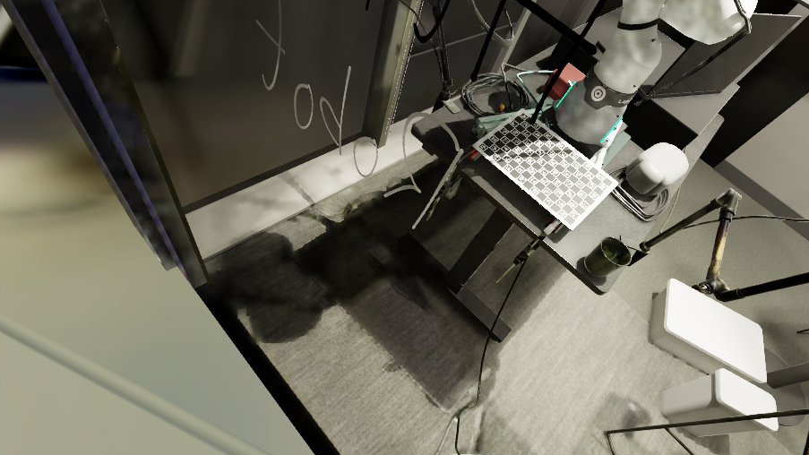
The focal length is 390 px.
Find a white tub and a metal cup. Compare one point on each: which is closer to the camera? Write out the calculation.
White tub: at (675, 321), depth ~ 165.2 cm
Metal cup: at (620, 255), depth ~ 84.3 cm
Depths: 84.3 < 165.2
Answer: metal cup
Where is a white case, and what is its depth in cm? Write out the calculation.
Position in the image: (664, 170)
Opposite edges: (632, 186), (680, 150)
Size in the image = sqrt((680 - 632)**2 + (186 - 150)**2) = 60 px
Real size ~ 15.8 cm
Depth = focal length * real size / size in the image = 390 * 15.8 / 60 = 102.7 cm
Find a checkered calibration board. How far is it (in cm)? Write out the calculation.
Position in the image: (556, 168)
Opposite edges: (498, 125), (595, 207)
Size in the image = sqrt((595 - 498)**2 + (207 - 125)**2) = 127 px
Real size ~ 30.1 cm
Depth = focal length * real size / size in the image = 390 * 30.1 / 127 = 92.4 cm
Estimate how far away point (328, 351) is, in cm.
138.6
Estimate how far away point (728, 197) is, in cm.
72.8
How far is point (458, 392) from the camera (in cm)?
142.1
